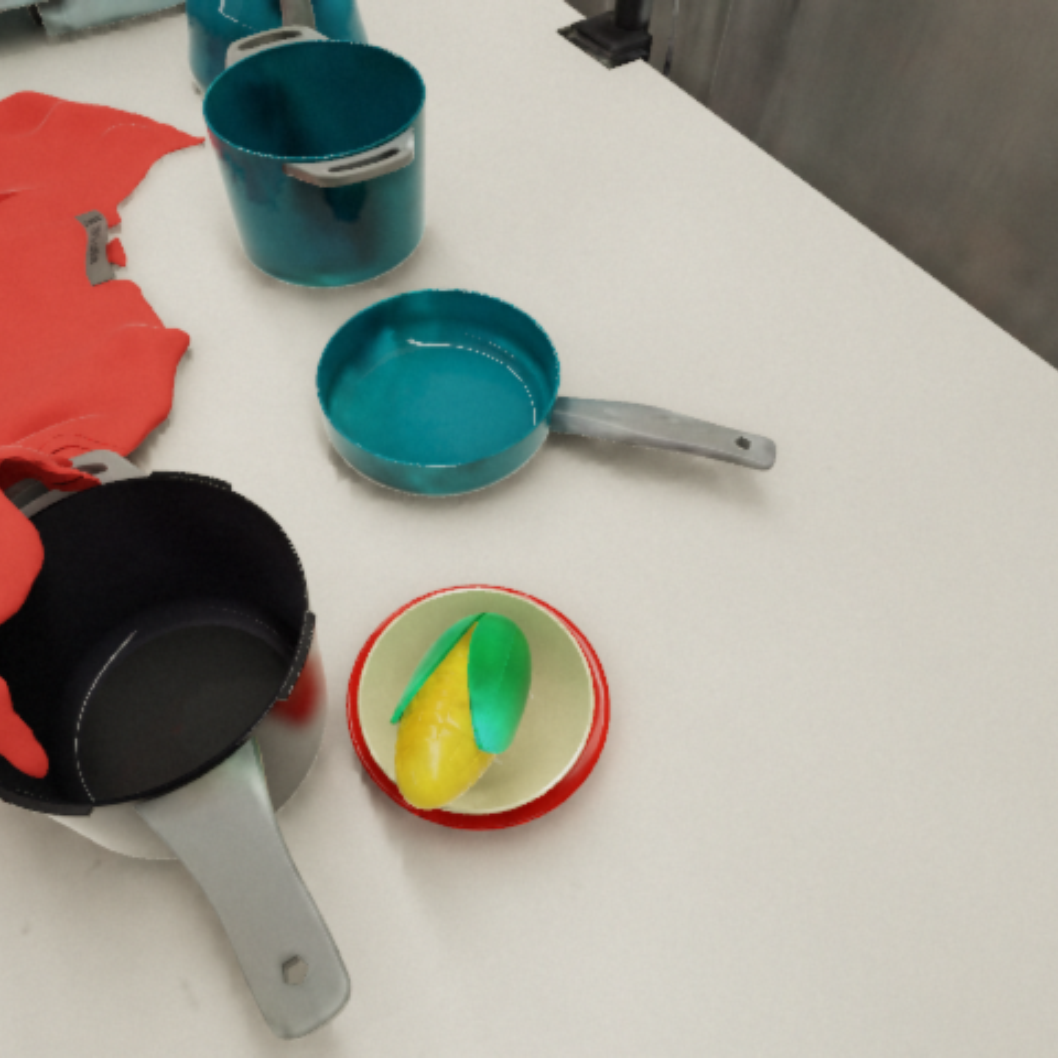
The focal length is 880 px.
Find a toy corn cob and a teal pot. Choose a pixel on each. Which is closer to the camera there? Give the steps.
Toy corn cob: at (468, 668), depth ≈ 28.5 cm
Teal pot: at (360, 106), depth ≈ 50.4 cm
Depths: 28.5 < 50.4
Closer: toy corn cob
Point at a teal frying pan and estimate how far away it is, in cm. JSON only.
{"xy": [422, 358], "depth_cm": 45.1}
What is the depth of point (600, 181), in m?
0.537
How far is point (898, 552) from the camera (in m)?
0.379
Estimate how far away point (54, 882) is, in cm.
31.0
